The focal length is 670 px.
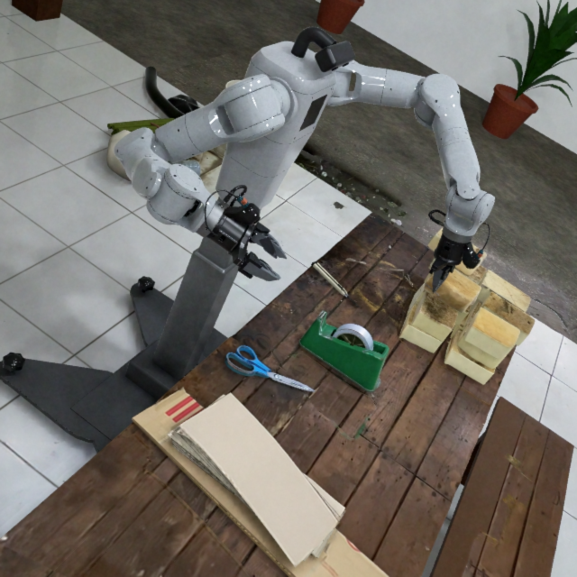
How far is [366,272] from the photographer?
194.5cm

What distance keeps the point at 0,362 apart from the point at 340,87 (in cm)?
132.7

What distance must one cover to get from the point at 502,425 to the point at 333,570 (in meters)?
1.150

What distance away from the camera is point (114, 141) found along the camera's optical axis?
121.65 inches

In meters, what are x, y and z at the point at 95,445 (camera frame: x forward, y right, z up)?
(2.003, -0.581, -0.472)

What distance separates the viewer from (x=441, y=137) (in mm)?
1671

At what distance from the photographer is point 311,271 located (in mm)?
1844

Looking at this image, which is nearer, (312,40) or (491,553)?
(312,40)

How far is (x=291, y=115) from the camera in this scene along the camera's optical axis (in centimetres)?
153.0

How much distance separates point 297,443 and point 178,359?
33.38 inches

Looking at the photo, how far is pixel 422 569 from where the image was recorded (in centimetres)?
127.0

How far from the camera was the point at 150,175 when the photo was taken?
1.271 meters

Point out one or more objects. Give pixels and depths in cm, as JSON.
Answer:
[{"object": "green tape dispenser", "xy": [335, 352], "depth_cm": 156.4}, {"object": "cream foam block", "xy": [433, 317], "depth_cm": 172.7}, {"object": "beige card", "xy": [292, 529], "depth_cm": 116.9}, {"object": "pale block", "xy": [521, 302], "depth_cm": 185.8}, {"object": "round-cornered block", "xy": [489, 327], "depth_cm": 170.0}]

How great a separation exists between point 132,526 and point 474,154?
112.9 cm

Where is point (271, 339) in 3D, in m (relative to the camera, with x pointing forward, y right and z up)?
(1.582, -0.040, -0.121)

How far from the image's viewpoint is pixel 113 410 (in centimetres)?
210.8

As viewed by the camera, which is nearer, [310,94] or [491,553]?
[310,94]

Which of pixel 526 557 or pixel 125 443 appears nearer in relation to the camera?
pixel 125 443
